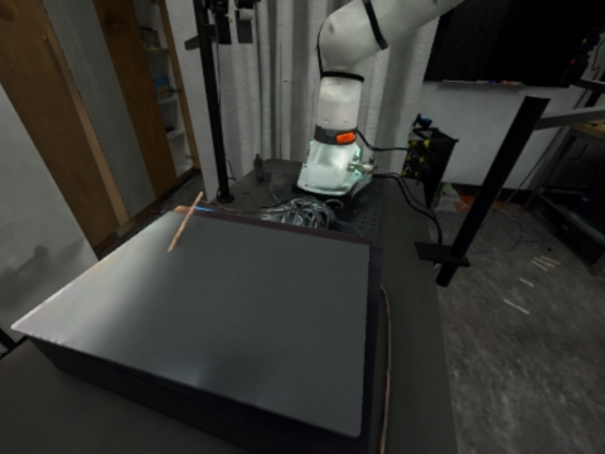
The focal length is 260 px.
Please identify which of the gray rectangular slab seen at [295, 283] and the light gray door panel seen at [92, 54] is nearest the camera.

The gray rectangular slab.

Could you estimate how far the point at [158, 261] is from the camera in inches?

Roughly 13 inches.

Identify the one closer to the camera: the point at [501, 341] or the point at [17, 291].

The point at [17, 291].

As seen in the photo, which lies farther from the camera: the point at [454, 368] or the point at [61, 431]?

The point at [454, 368].

